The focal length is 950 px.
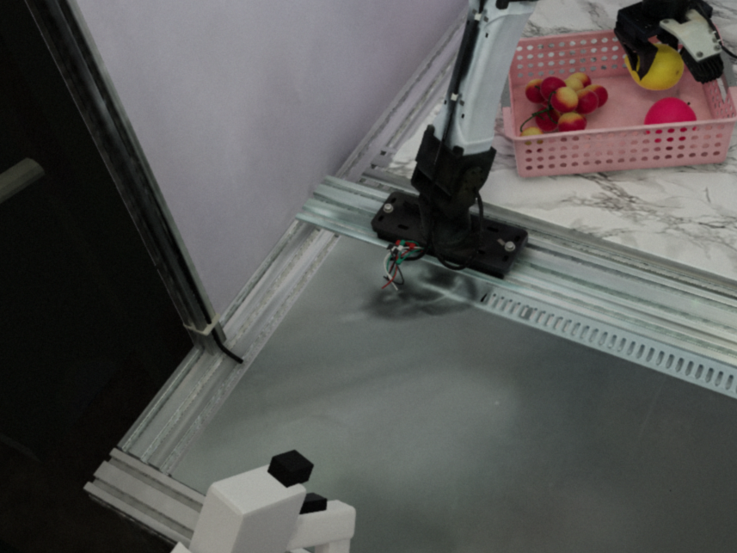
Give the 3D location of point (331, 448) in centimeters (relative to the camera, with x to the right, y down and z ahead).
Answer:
(-4.3, 19.6, 110.0)

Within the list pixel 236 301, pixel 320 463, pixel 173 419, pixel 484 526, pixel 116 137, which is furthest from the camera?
pixel 236 301

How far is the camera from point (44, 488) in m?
2.006

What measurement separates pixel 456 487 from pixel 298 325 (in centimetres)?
29.8

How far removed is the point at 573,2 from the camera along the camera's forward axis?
154.4cm

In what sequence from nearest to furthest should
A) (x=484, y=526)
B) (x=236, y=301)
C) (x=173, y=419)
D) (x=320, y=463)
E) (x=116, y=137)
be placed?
(x=116, y=137)
(x=484, y=526)
(x=320, y=463)
(x=173, y=419)
(x=236, y=301)

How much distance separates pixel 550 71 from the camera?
144.5 centimetres

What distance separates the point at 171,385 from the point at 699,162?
2.438ft

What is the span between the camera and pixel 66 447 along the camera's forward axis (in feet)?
6.764

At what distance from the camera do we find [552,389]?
3.631 ft

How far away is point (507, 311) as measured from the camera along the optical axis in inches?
46.59

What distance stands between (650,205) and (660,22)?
23.2cm

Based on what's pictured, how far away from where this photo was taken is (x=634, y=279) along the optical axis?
1.194 metres

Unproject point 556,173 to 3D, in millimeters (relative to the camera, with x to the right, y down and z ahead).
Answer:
(254, -140, 1300)

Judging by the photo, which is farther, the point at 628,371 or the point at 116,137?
the point at 628,371

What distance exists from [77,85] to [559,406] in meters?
0.623

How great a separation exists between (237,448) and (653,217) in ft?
1.960

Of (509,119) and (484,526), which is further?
(509,119)

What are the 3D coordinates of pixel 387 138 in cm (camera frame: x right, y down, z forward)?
(2.8, -20.8, 142.4)

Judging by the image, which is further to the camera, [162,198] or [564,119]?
[564,119]

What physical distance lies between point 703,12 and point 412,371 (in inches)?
22.53

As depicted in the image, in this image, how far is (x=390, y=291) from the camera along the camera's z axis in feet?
4.033

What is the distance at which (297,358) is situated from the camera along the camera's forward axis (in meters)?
1.186
